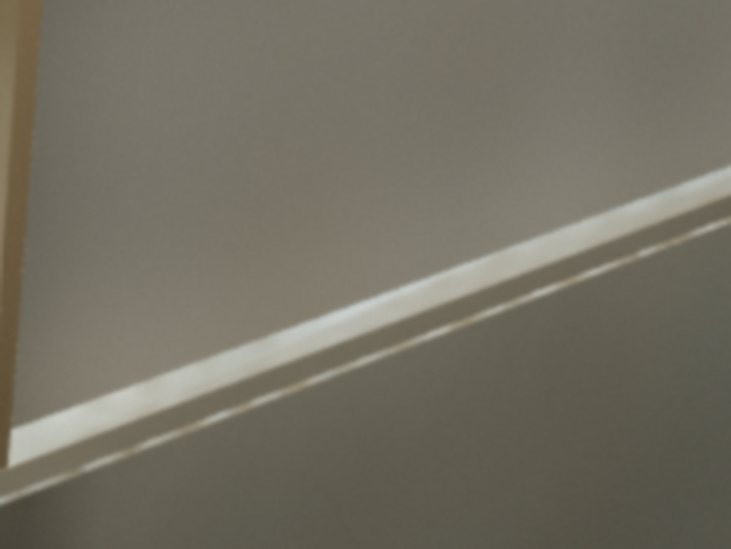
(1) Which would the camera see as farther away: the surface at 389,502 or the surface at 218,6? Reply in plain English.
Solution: The surface at 389,502 is the more distant one.
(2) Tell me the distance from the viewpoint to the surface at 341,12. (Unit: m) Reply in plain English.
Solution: That's 1.17 m.
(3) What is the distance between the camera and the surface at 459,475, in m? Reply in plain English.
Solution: The surface at 459,475 sits about 1.33 m away.
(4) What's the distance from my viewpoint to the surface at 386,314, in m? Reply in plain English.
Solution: The depth is 1.26 m.
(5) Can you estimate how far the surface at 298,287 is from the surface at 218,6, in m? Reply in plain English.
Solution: Estimated: 0.15 m.
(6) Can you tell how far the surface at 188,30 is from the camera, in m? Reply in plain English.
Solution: 1.12 m or so.
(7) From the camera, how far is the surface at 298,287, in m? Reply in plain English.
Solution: Around 1.23 m.
